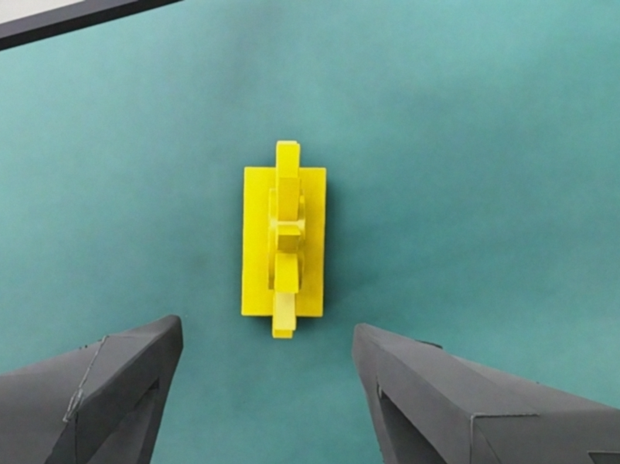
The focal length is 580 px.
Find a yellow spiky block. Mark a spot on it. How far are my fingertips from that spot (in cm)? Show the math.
Where the fingertips would meet: at (267, 322), depth ≈ 16.0 cm
Yellow spiky block: at (278, 267), depth ≈ 15.7 cm
Ahead = object depth − fingertip depth = 15.7 − 16.0 = -0.3 cm
Right of the fingertips ≈ 0.3 cm
Down from the fingertips ≈ -1.5 cm
Straight-line distance = √(ahead² + right² + down²) = √((-0.3)² + 0.3² + (-1.5)²) = 1.6 cm
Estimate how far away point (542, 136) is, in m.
0.197
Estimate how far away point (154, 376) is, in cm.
13.4
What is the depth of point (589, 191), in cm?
19.7
